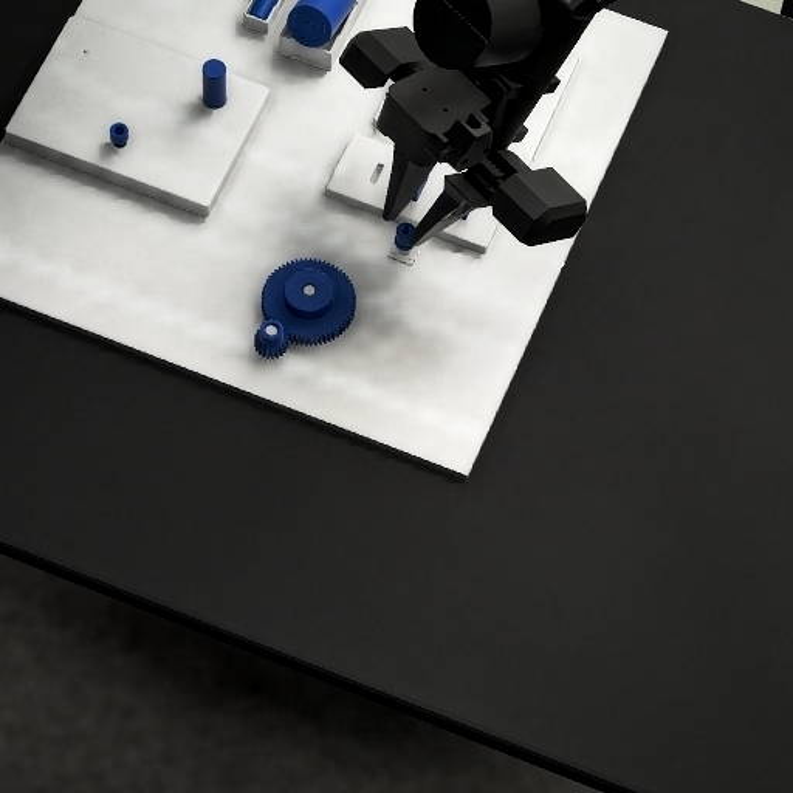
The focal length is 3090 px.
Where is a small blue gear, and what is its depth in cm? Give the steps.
Location: (264, 343)
Endpoints: (271, 319), (271, 355)
Size in the image = 355 − 319 = 36 px
Real size ≈ 2.5 cm
Depth = focal length × real size ÷ size in the image = 3090 × 2.5 ÷ 36 = 214.6 cm
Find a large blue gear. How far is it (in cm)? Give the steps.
Location: (310, 322)
Endpoints: (278, 269), (342, 333)
Size in the image = √((342 − 278)² + (333 − 269)²) = 91 px
Real size ≈ 6.1 cm
Depth = focal length × real size ÷ size in the image = 3090 × 6.1 ÷ 91 = 207.1 cm
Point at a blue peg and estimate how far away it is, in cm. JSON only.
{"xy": [219, 87], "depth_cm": 207.8}
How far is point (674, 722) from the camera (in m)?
1.914
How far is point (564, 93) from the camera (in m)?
2.134
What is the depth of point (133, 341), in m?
2.022
